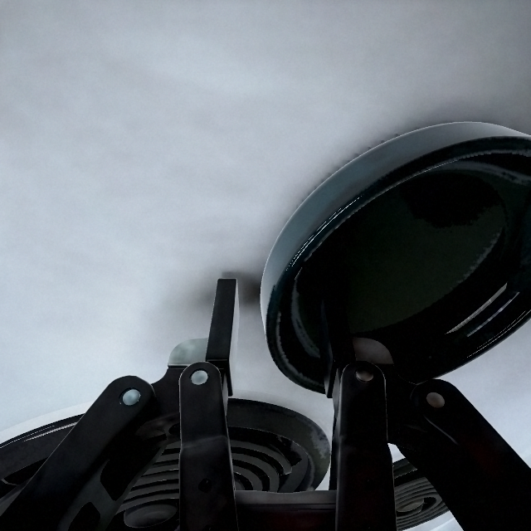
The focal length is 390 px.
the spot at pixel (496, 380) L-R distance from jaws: 153 millimetres right.
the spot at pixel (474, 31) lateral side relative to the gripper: Right.
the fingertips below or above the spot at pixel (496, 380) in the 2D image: Above.
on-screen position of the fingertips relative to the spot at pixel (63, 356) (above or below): Above.
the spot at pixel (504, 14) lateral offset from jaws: 63 millimetres right.
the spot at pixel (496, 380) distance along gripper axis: 44 millimetres.
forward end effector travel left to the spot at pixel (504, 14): 24 millimetres.
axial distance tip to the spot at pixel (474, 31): 22 millimetres.
